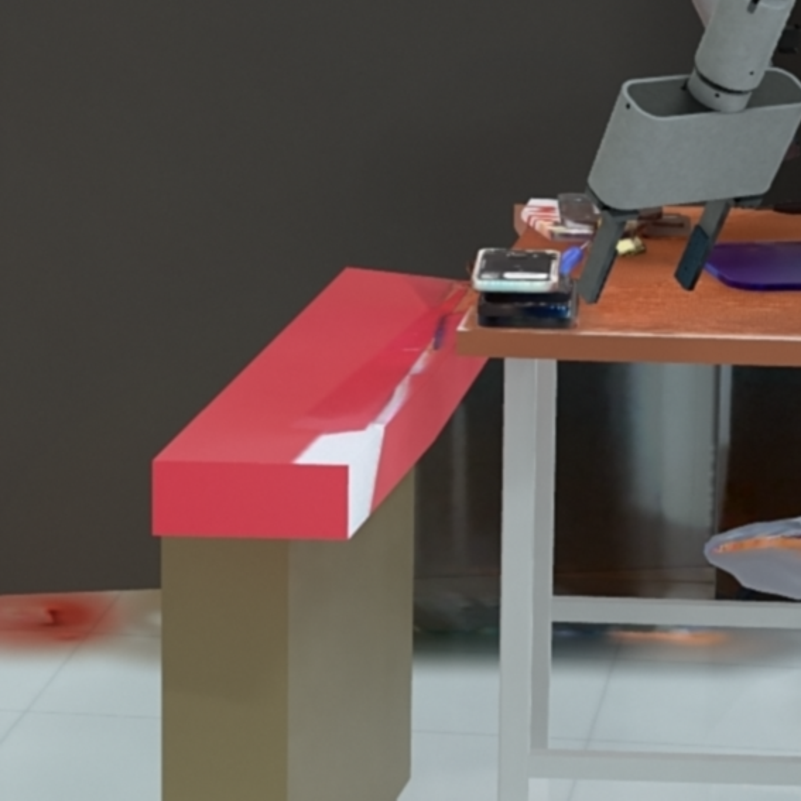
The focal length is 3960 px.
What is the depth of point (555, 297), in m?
3.28
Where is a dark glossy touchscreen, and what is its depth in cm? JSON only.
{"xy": [514, 322], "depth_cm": 326.6}
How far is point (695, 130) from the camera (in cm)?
291.9
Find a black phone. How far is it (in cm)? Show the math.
Position in the image: (560, 310)
Opposite edges: (477, 304), (569, 312)
Span in the image = sqrt((569 - 477)^2 + (312 - 304)^2) = 92 px
Actual span: about 7.6 cm
Depth = focal length * actual span / span in the image = 3960 * 7.6 / 92 = 327.1 cm
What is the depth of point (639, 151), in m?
2.91
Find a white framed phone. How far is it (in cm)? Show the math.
Position in the image: (499, 270)
Opposite edges: (473, 269), (559, 271)
Span in the image = sqrt((559 - 473)^2 + (271 - 269)^2) = 86 px
Actual span: about 7.2 cm
Depth = focal length * actual span / span in the image = 3960 * 7.2 / 86 = 331.5 cm
